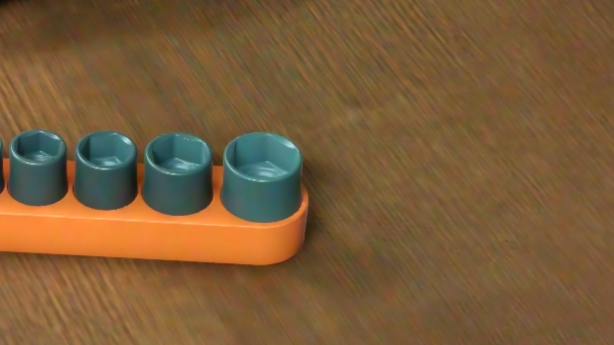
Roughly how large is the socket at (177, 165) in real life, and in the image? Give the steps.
Real size ≈ 1.7 cm
Opposite edges: (177, 132), (177, 215)
Apparent size = 215 − 132 = 83 px
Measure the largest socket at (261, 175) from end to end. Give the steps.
Real size ≈ 1.9 cm
Opposite edges: (261, 132), (261, 222)
Apparent size = 222 − 132 = 90 px
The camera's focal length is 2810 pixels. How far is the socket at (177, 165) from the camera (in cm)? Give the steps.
Depth = focal length × real size / apparent size = 2810 × 1.7 / 83 = 57.6 cm
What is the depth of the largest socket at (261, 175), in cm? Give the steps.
Depth = focal length × real size / apparent size = 2810 × 1.9 / 90 = 59.3 cm
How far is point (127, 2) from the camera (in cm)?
62.2
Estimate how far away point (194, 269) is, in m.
0.553
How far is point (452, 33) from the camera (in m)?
0.617
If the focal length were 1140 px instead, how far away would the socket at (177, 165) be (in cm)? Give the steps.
Depth = focal length × real size / apparent size = 1140 × 1.7 / 83 = 23.3 cm
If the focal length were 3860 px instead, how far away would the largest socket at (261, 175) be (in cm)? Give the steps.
Depth = focal length × real size / apparent size = 3860 × 1.9 / 90 = 81.5 cm
